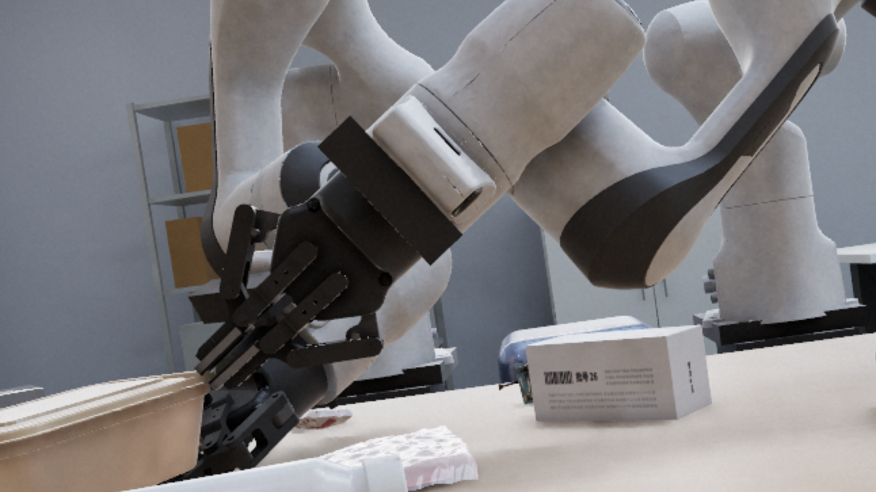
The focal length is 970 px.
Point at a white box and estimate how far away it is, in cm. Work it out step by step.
Position in the image: (595, 376)
Endpoints: (530, 384), (707, 370)
Size in the image = √((707 - 530)² + (384 - 370)²) = 178 px
True size ≈ 14.1 cm
Distance from the camera = focal length · true size / size in the image = 970 · 14.1 / 178 = 76.8 cm
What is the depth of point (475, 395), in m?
0.997
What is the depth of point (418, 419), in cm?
88.9
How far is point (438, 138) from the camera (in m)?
0.542
